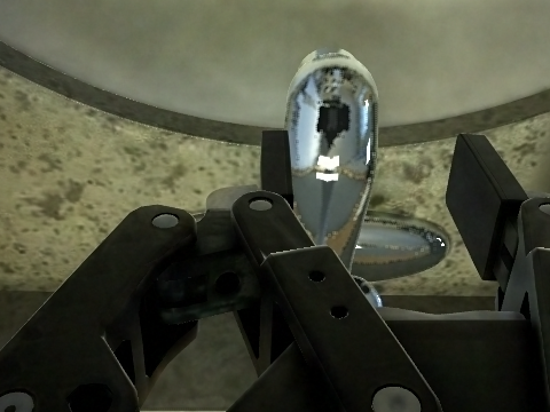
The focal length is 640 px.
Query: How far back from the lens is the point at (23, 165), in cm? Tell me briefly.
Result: The point at (23, 165) sits 31.0 cm from the camera.
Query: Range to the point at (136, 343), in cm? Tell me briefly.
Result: The point at (136, 343) appears at a camera distance of 10.8 cm.
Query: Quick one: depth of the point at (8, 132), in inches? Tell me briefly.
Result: From the viewpoint of this photo, the point at (8, 132) is 11.7 in away.
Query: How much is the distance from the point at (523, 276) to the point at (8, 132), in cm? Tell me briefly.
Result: The distance of the point at (523, 276) from the point at (8, 132) is about 25.2 cm.
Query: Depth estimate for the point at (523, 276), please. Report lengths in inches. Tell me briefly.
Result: In this image, the depth of the point at (523, 276) is roughly 4.5 in.
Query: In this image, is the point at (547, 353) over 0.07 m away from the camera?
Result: Yep.
